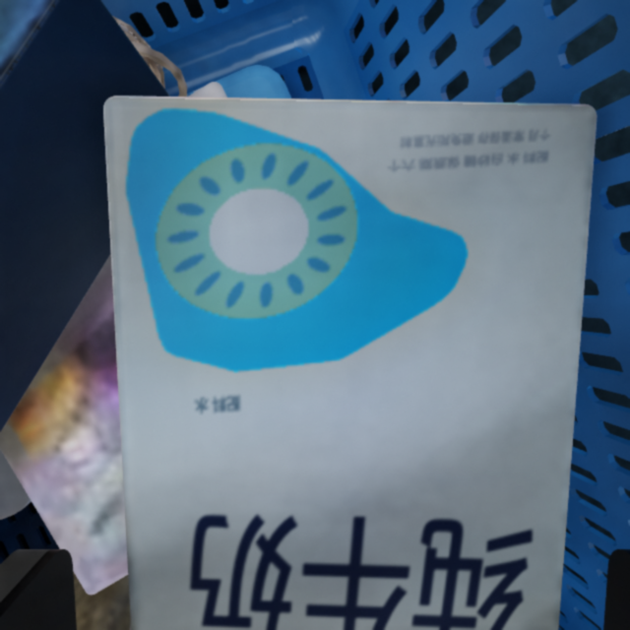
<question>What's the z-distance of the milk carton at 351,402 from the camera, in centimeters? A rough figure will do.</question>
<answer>7 centimeters</answer>
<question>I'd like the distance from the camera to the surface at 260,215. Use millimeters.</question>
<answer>64 millimeters</answer>
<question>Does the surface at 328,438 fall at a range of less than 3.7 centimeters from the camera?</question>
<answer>no</answer>
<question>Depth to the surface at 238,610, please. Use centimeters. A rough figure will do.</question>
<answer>7 centimeters</answer>
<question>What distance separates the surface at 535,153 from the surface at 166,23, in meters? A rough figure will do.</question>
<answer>0.13 meters</answer>
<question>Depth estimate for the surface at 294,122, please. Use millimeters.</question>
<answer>62 millimeters</answer>
